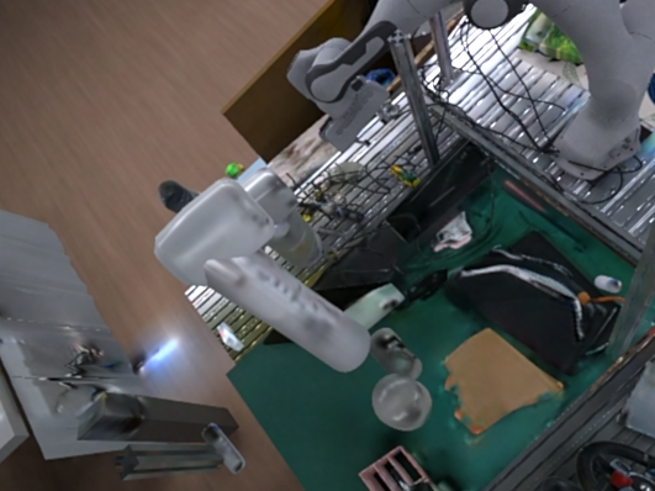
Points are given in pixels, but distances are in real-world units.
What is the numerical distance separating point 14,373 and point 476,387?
1571mm

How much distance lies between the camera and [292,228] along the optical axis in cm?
143.0

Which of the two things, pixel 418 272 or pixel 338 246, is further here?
pixel 338 246

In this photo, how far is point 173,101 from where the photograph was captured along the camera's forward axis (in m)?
2.985

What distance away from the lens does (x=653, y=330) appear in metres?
1.321

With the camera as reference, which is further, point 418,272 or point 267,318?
point 418,272

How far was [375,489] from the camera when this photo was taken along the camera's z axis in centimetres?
134.2

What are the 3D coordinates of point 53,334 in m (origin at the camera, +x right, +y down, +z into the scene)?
(-1.124, 0.365, 2.274)

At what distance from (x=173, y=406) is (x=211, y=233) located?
1.197 m

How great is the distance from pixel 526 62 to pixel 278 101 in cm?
90.6

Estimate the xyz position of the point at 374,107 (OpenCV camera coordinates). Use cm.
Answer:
(12.2, -36.0, 144.5)

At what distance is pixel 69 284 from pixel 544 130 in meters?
2.207

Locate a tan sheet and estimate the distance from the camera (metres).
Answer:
(489,391), 1.393 metres

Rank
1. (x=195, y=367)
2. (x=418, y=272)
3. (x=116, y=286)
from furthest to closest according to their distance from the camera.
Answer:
(x=116, y=286), (x=195, y=367), (x=418, y=272)

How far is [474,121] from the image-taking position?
5.290 feet

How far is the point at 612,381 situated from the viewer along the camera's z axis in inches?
52.42

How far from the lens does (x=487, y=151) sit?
5.230 feet

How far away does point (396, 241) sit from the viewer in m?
1.589
